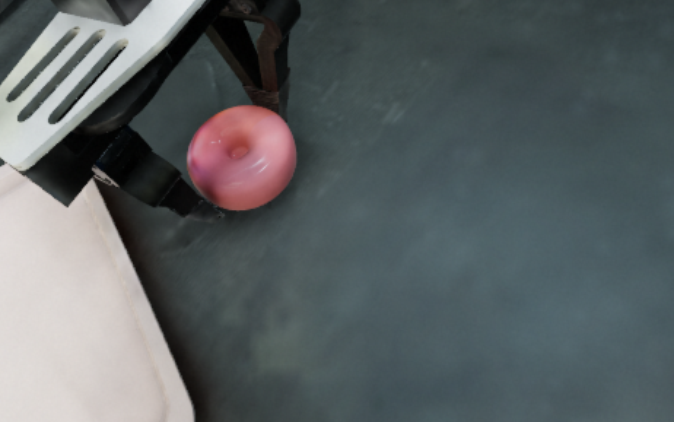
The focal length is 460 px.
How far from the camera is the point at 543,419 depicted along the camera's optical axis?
0.673 ft

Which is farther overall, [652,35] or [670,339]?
[652,35]

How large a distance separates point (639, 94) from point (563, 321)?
122mm

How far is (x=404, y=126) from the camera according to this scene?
0.876 feet

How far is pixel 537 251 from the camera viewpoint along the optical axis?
0.23 metres

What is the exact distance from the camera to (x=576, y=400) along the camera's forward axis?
20.7cm

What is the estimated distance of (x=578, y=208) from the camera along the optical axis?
0.24 meters

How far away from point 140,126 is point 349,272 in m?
0.17

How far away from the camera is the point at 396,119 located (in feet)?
0.89

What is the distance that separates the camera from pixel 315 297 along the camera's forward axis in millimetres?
229

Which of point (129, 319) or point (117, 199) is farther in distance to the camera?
point (117, 199)

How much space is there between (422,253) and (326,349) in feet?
0.20

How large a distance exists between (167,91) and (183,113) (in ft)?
0.09

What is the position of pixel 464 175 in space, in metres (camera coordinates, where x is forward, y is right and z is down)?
(0.251, 0.055, -0.021)

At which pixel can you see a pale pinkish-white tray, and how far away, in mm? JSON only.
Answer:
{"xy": [5, 298], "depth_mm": 237}

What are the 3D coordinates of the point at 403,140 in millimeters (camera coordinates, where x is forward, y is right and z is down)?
(263, 29, -41)

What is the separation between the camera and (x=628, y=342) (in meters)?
0.21
